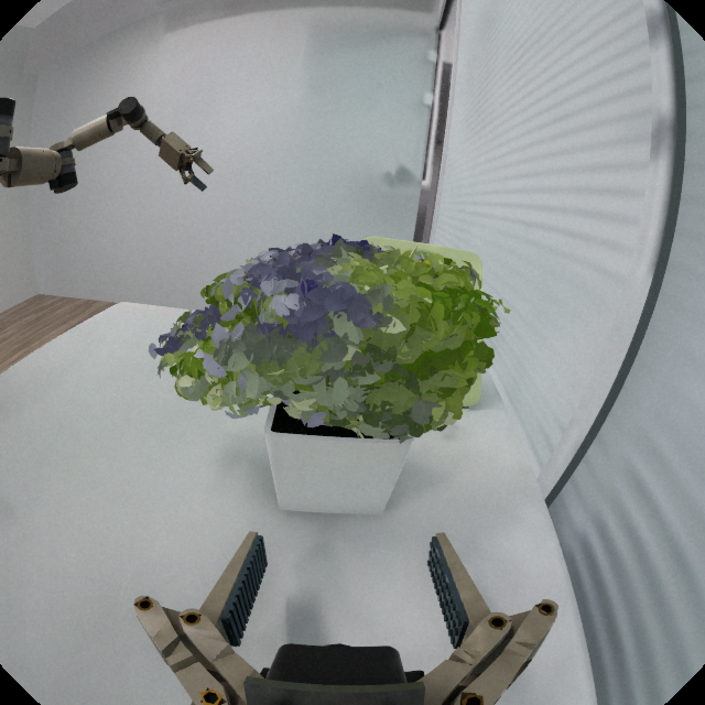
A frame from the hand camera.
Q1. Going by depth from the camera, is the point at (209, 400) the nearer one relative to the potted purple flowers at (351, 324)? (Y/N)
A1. N

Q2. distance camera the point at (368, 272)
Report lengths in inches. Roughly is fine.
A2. 6 in

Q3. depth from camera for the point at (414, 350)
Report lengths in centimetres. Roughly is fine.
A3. 13 cm

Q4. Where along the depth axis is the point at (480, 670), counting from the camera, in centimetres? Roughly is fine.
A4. 7 cm

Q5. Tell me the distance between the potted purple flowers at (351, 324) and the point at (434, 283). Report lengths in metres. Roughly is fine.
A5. 0.05 m

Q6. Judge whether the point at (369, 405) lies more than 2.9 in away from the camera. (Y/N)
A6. Y

